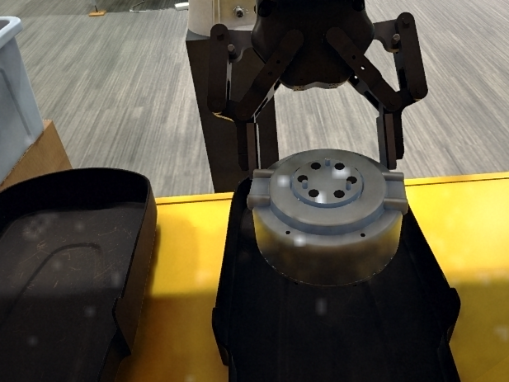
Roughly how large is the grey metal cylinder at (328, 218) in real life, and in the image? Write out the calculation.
Physical size ≈ 8.7 cm
Edges: (253, 218), (402, 218)
Apparent size = 402 - 253 = 149 px
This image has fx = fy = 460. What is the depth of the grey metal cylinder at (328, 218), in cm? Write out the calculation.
Depth = focal length · physical size / apparent size = 460 · 8.7 / 149 = 26.9 cm
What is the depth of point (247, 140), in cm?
30.4
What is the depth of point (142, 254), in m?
0.33
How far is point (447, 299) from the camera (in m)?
0.28
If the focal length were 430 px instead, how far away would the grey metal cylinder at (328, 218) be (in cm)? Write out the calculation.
Depth = focal length · physical size / apparent size = 430 · 8.7 / 149 = 25.1 cm
